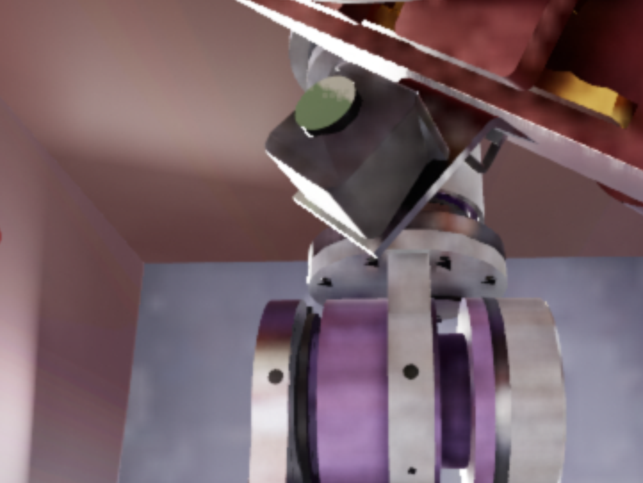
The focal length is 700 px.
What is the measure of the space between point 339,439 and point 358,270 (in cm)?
10.3

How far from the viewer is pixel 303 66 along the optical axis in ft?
1.704

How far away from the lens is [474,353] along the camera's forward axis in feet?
1.150

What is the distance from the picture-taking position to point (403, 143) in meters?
0.126

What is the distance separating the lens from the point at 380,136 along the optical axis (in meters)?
0.122

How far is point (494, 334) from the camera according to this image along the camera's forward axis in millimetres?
358

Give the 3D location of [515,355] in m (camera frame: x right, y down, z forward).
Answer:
(0.100, 0.059, 0.347)

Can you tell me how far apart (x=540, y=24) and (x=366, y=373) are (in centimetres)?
27.1

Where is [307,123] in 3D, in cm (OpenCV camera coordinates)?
(-0.2, -2.0, 12.6)

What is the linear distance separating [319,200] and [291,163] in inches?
0.41

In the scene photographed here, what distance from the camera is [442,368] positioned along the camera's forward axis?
370 mm

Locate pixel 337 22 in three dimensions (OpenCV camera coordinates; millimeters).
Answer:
(4, -45, 151)

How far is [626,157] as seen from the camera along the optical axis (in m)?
0.099

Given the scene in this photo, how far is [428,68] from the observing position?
5.14 inches

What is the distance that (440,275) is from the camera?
40.9 cm

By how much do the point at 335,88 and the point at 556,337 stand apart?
0.875ft
